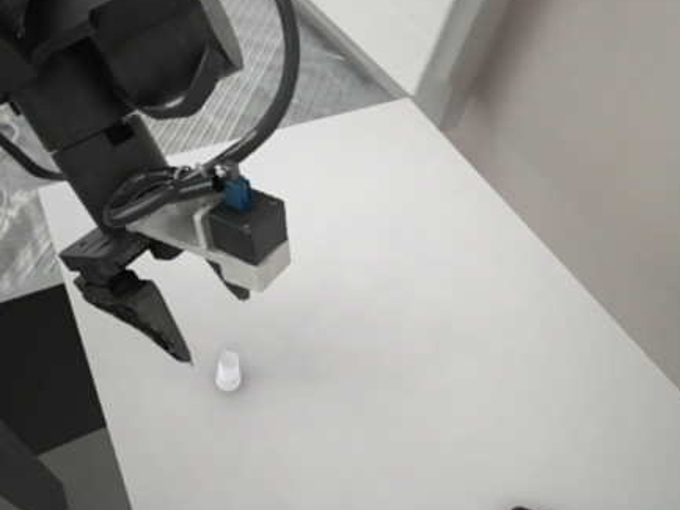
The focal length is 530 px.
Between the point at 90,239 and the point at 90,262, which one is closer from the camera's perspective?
the point at 90,262

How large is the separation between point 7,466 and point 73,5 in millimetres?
724

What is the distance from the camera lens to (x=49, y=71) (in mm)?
264

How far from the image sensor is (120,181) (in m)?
0.294

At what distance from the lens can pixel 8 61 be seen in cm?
23.1

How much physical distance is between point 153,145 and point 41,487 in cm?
79.1

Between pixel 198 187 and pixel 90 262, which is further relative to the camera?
pixel 90 262

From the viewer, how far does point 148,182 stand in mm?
291

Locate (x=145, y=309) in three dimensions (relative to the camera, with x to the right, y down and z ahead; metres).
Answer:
(-0.115, 0.030, 0.305)

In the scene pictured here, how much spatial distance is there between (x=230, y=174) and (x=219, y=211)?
2.2cm

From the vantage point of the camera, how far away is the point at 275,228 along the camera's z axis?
0.272m

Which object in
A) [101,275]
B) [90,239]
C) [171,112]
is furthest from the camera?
[90,239]

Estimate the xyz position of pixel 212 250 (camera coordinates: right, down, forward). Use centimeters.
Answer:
(-7.0, -0.4, 27.9)

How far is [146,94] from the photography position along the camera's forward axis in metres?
0.276

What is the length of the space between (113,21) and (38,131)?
8.0 cm

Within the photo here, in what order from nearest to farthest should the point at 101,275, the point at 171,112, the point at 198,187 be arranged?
the point at 198,187 < the point at 171,112 < the point at 101,275

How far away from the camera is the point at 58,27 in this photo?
24.3cm

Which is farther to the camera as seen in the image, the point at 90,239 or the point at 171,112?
the point at 90,239

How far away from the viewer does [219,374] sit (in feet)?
1.381

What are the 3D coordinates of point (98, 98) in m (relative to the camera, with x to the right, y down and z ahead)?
(-0.134, -0.087, 0.279)

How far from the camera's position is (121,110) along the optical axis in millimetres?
291

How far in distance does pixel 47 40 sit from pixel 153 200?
0.295ft

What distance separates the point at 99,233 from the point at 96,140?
0.219 feet
